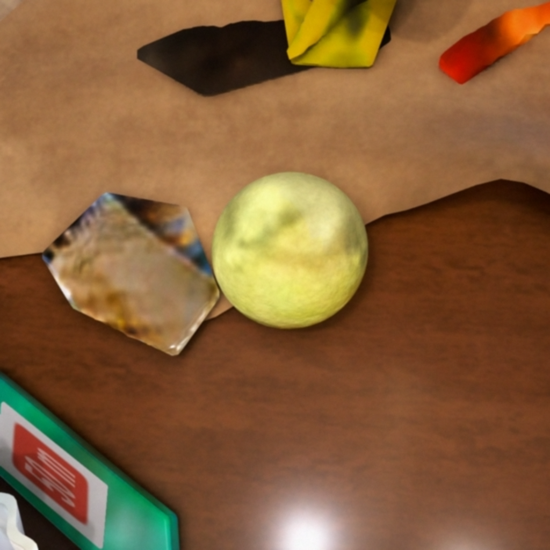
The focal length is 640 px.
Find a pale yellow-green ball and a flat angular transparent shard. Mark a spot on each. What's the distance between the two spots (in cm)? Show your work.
Pale yellow-green ball: pixel (274, 274), depth ≈ 24.0 cm
Flat angular transparent shard: pixel (130, 275), depth ≈ 29.5 cm
Offset across the image ≈ 6.7 cm
Depth offset = 29.5 - 24.0 = 5.5 cm
Straight-line distance = √(offset across the image² + depth offset²) = √(6.7² + 5.5²) = 8.7 cm
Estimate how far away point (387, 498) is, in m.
0.263
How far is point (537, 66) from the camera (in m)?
0.305
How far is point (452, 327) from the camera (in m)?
0.281
